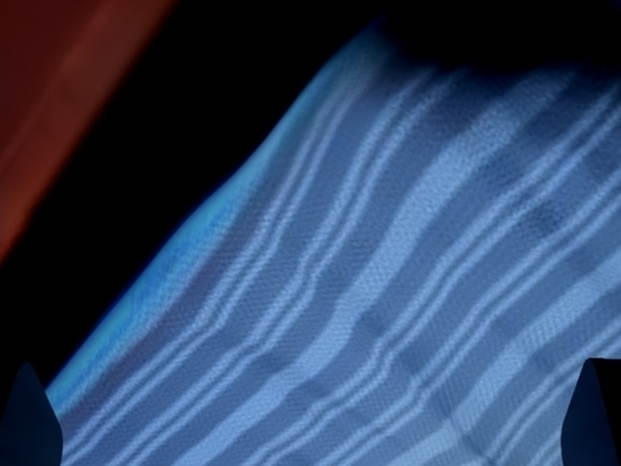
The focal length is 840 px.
- Distance of the spot at pixel <88, 261> from the lens? (in cm)
- 108.1 cm
- quick check: the spot at pixel <541, 79> or the spot at pixel <44, 299> closer to cam?
- the spot at pixel <541, 79>
- What's the range from the camera to the spot at pixel <93, 197>? (in cm)
- 102.5 cm
- Where along the depth axis is the spot at pixel <216, 41>, counting from the camera? (in cm)
- 88.7 cm
- Measure the straight-line distance from the spot at pixel <93, 197> to the spot at pixel <135, 395>. (in cm)
- 50.1 cm
- What's the distance from my viewpoint to the spot at pixel <484, 43>? (in cm)
- 42.4 cm
